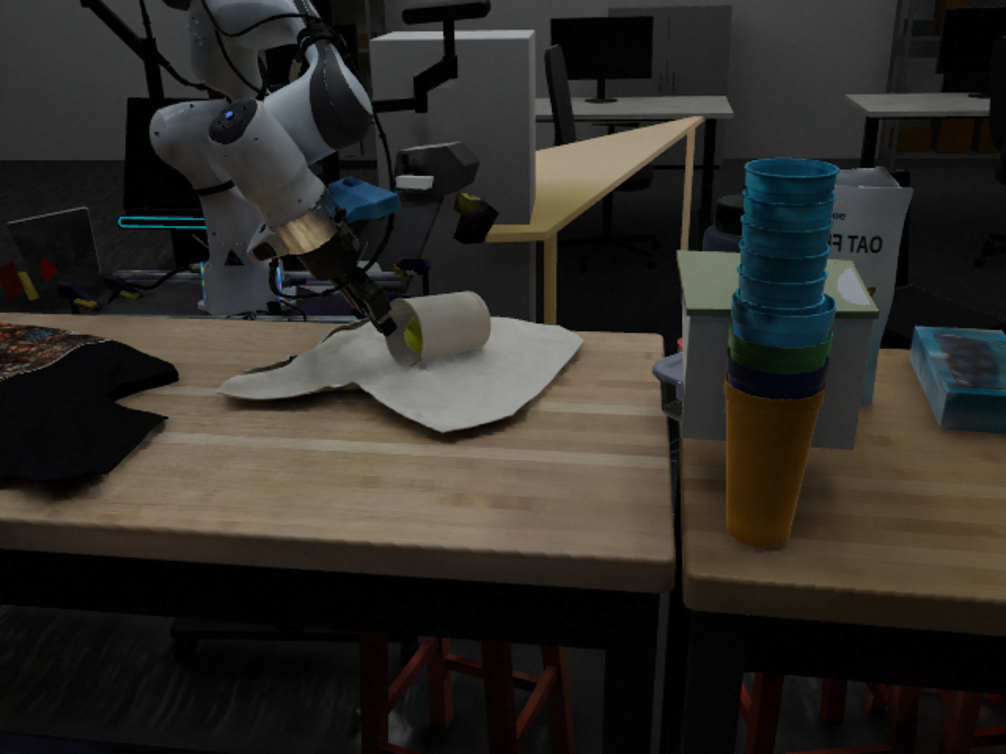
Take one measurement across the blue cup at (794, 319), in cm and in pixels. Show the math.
Actual size: about 8.4 cm
Opposite edges: (732, 319), (834, 319)
Size in pixels = 834 - 732 = 102 px
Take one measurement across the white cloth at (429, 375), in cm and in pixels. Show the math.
Actual size: about 40.9 cm
Opposite edges: (240, 375), (556, 375)
Size in pixels = 556 - 240 = 316 px
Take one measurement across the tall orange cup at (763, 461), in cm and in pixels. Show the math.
Actual size: about 7.0 cm
Opposite edges: (726, 458), (806, 466)
Size in pixels = sqrt((806 - 726)^2 + (466 - 458)^2) = 80 px
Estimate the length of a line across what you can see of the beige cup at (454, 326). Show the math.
Actual size: about 14.0 cm
Opposite edges: (389, 334), (490, 323)
Size in pixels = sqrt((490 - 389)^2 + (334 - 323)^2) = 102 px
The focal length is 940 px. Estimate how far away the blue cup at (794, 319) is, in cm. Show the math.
Distance from the camera = focal length * actual size / size in pixels = 940 * 8.4 / 102 = 77.4 cm
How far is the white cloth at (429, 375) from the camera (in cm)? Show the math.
Distance from the camera = focal length * actual size / size in pixels = 940 * 40.9 / 316 = 121.7 cm
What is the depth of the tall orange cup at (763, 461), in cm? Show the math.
Distance from the camera = focal length * actual size / size in pixels = 940 * 7.0 / 80 = 82.2 cm
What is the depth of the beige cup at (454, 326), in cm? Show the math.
Distance from the camera = focal length * actual size / size in pixels = 940 * 14.0 / 102 = 129.0 cm
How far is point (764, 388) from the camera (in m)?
0.81
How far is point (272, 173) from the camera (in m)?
1.09
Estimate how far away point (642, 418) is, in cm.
114.2
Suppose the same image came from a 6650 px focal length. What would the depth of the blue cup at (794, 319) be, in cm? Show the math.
Distance from the camera = focal length * actual size / size in pixels = 6650 * 8.4 / 102 = 547.6 cm
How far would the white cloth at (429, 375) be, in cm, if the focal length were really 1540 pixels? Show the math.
Distance from the camera = focal length * actual size / size in pixels = 1540 * 40.9 / 316 = 199.3 cm
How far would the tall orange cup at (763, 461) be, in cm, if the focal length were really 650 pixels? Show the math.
Distance from the camera = focal length * actual size / size in pixels = 650 * 7.0 / 80 = 56.9 cm
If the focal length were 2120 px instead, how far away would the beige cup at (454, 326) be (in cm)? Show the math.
Distance from the camera = focal length * actual size / size in pixels = 2120 * 14.0 / 102 = 291.0 cm
